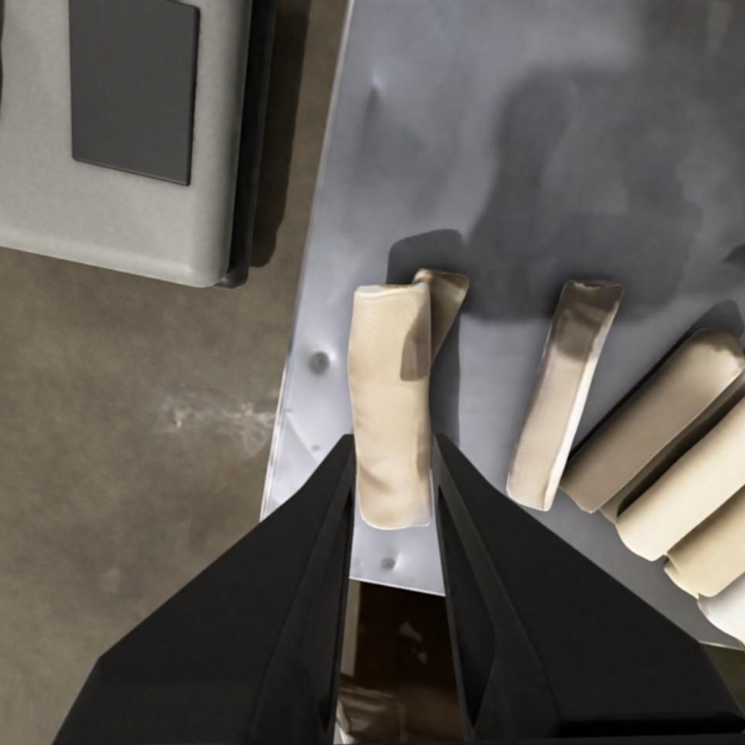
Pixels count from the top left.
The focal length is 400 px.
Input: How far is the beige cylindrical roll seen at (393, 467) from the end of the gripper fingers?
Output: 4.0 cm
Input: Is the surface at (677, 59) still farther away than 12 cm along the line the tool tip is pointing?
Output: no
Input: How far off is the surface at (459, 265) from the hand's fingertips?
Output: 8.5 cm
Input: Is the gripper going to be short of the surface at (546, 197) even after moving 20 cm in the direction it points?
Output: no
Input: pointing line of jaws within 4 cm of the surface at (546, 197)
Output: no
Input: For alignment with the surface at (677, 59), what lateral step should the arm take?
Output: 10.3 cm right
